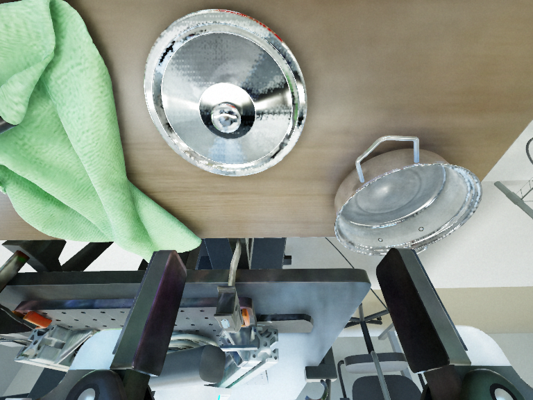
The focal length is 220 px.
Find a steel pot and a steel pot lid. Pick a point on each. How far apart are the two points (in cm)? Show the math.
Steel pot: pixel (375, 194), depth ≈ 18.8 cm
Steel pot lid: pixel (236, 107), depth ≈ 13.5 cm
Gap in the image plane ≈ 12.3 cm
Depth gap = 18.8 - 13.5 = 5.3 cm
Straight-line distance = √(gap in the image plane² + depth gap²) = √(12.3² + 5.3²) = 13.4 cm
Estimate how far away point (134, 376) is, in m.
0.06
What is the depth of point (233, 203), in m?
0.20
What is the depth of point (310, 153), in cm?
16.3
